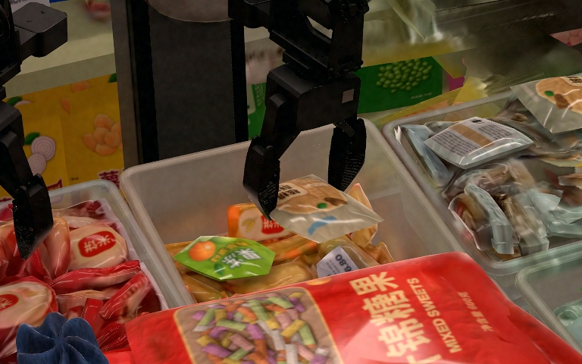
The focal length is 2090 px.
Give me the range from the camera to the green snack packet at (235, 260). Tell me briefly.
Close to 2.29 metres.

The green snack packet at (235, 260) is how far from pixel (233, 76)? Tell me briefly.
Roughly 0.41 metres.

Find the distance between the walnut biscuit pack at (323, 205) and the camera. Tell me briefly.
Close to 2.14 metres.

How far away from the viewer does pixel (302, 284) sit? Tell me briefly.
2.05 metres, roughly.

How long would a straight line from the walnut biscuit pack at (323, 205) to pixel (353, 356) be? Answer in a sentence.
It's about 0.24 metres.

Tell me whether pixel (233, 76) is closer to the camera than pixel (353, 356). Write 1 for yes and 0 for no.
0

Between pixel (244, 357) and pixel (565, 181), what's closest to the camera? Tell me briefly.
Should be pixel (244, 357).

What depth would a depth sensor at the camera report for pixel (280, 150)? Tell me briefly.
Maybe 2.10 metres.

